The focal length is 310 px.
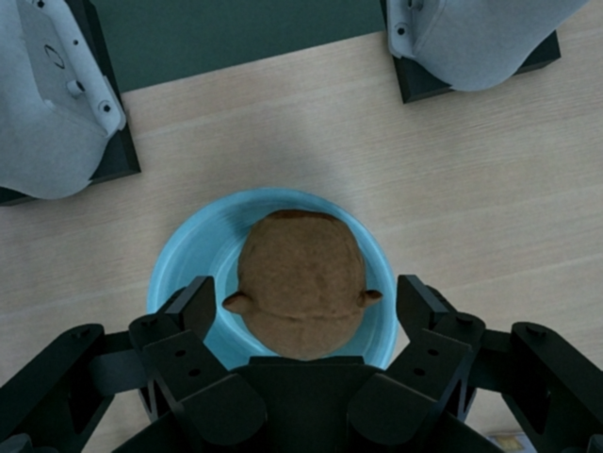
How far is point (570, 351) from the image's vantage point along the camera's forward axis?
0.271 ft

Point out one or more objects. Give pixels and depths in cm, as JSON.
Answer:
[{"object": "brown plush toy", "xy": [299, 285], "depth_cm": 19.2}]

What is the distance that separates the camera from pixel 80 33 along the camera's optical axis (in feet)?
1.126

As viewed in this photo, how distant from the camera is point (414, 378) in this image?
0.066m

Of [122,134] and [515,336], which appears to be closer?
[515,336]

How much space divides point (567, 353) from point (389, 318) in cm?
22.4

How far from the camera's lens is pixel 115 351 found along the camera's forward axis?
93 millimetres

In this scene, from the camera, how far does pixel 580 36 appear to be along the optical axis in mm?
368

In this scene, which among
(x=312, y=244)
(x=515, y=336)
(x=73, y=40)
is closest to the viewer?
(x=515, y=336)

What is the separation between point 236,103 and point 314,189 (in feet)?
0.463

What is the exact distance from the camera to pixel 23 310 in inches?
15.51

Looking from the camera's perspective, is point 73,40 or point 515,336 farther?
point 73,40

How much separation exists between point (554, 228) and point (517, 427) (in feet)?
0.843

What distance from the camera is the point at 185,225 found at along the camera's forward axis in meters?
0.295

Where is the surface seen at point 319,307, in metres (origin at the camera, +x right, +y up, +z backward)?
(0.012, -0.051, -0.194)

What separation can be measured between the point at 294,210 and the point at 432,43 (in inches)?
9.07

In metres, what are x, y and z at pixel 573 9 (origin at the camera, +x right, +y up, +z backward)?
(0.208, 0.166, -0.237)

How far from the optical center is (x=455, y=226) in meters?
0.382
